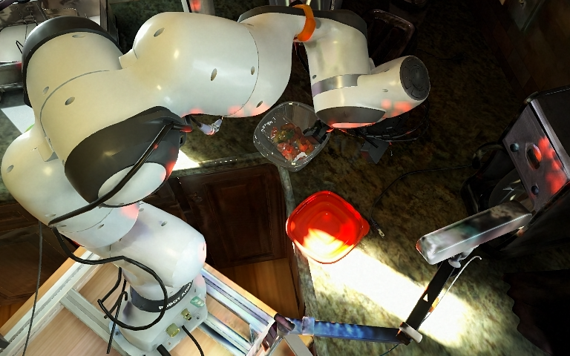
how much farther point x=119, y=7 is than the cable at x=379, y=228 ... 39.0 centimetres
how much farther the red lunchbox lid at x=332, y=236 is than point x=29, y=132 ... 54.6 centimetres
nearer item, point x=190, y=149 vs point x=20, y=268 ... point x=190, y=149
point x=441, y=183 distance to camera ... 112.7 centimetres
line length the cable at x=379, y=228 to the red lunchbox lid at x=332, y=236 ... 10.5 centimetres
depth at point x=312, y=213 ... 109.2 centimetres
